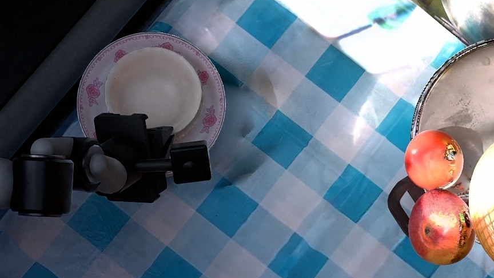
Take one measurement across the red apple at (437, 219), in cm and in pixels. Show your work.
Physical size ≈ 8.8 cm
Edge pixels: (430, 189), (449, 264)
Size in pixels = √((449 − 430)² + (264 − 189)²) = 77 px
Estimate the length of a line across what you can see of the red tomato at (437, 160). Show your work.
Physical size ≈ 6.8 cm
Edge pixels: (404, 160), (462, 160)
Size in pixels = 462 − 404 = 58 px
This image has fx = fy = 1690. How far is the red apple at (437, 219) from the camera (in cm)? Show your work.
Depth = focal length × physical size / size in pixels = 1690 × 8.8 / 77 = 193.1 cm
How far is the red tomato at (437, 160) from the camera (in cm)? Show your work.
Depth = focal length × physical size / size in pixels = 1690 × 6.8 / 58 = 198.1 cm
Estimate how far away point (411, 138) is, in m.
2.01
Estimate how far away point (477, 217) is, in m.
1.90
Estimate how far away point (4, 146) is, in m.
2.14
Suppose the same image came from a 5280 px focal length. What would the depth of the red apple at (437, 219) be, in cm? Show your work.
Depth = focal length × physical size / size in pixels = 5280 × 8.8 / 77 = 603.4 cm
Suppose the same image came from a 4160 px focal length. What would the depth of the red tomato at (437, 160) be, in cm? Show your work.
Depth = focal length × physical size / size in pixels = 4160 × 6.8 / 58 = 487.7 cm
